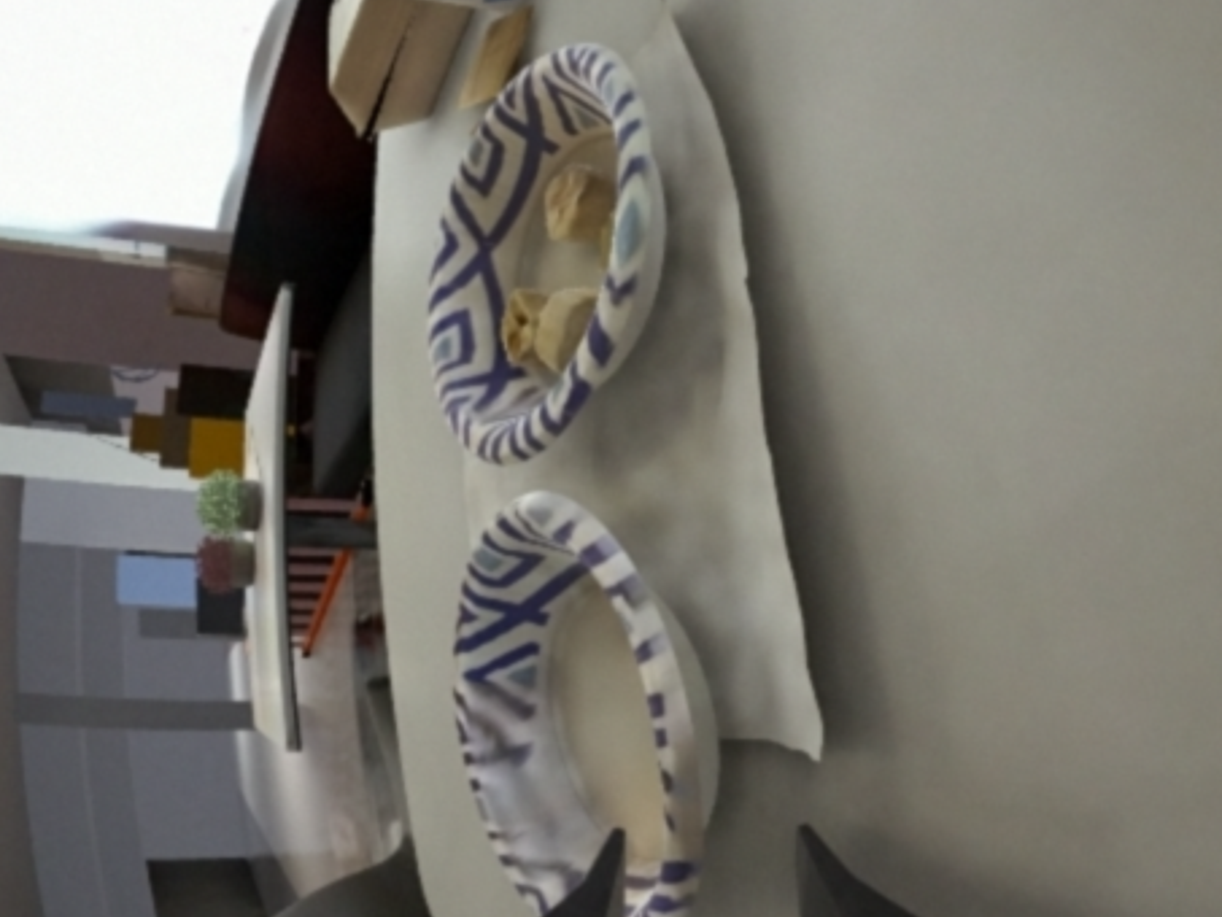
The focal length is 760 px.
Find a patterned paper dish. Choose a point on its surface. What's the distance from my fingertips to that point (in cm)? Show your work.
Where the fingertips would meet: pixel (710, 849), depth ≈ 15.5 cm
Patterned paper dish: pixel (524, 136), depth ≈ 29.4 cm
Ahead = object depth - fingertip depth = 29.4 - 15.5 = 13.9 cm
Right of the fingertips ≈ -6.8 cm
Down from the fingertips ≈ -20.8 cm
Straight-line distance = √(ahead² + right² + down²) = √(13.9² + (-6.8)² + (-20.8)²) = 25.9 cm
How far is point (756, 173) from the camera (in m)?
0.216
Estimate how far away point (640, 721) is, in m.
0.231
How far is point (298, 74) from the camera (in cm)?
129.5
